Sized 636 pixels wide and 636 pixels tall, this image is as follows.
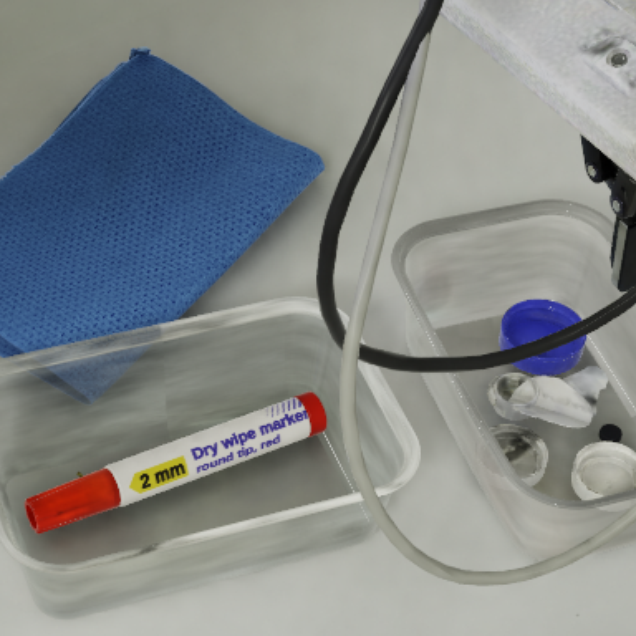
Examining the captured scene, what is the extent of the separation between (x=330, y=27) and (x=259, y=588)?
1.272 ft

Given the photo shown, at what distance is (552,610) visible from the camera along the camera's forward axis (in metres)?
0.846

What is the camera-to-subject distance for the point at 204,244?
0.966m

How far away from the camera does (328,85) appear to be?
1.085 metres

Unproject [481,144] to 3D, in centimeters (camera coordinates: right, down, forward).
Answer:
(8.4, -8.9, 105.9)

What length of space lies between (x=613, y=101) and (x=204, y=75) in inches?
17.76

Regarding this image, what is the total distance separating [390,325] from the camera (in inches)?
37.77

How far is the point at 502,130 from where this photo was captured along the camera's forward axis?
1069 mm

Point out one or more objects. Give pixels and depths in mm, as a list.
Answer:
- dry wipe marker [209,446]: 872 mm
- blue cloth [67,217]: 963 mm

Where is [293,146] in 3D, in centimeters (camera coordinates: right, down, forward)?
(-1.2, -8.4, 101.7)

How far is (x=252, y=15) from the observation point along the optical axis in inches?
44.26

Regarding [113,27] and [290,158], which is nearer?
[290,158]

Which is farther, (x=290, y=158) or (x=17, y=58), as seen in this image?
(x=17, y=58)

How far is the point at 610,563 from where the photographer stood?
866 mm

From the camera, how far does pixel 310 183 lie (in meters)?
1.012

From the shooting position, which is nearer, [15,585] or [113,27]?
[15,585]

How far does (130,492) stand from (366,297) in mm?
302

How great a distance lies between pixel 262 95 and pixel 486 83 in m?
0.120
